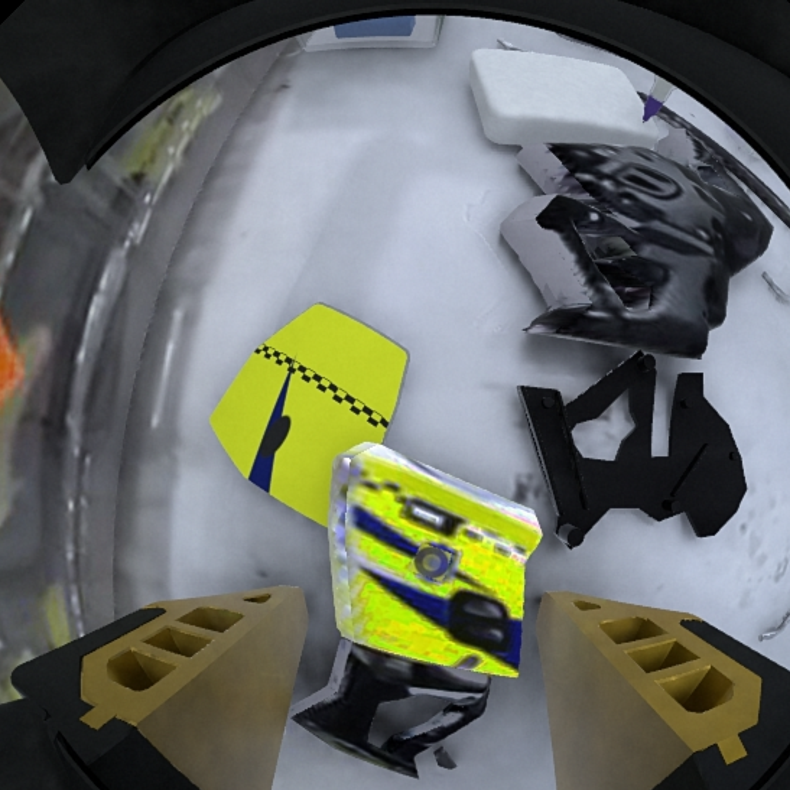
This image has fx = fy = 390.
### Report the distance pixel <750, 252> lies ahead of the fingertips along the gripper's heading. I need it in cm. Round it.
Estimated 3 cm.

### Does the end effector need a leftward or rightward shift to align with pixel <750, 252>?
Easy: right.

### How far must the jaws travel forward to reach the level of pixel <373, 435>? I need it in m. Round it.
About 0.02 m.

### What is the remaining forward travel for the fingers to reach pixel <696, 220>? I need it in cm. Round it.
Estimated 3 cm.

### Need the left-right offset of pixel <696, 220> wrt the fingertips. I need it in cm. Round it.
Around 8 cm right.

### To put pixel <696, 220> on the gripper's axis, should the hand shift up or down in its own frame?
Move up.

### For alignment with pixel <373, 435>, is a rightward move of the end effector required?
nope

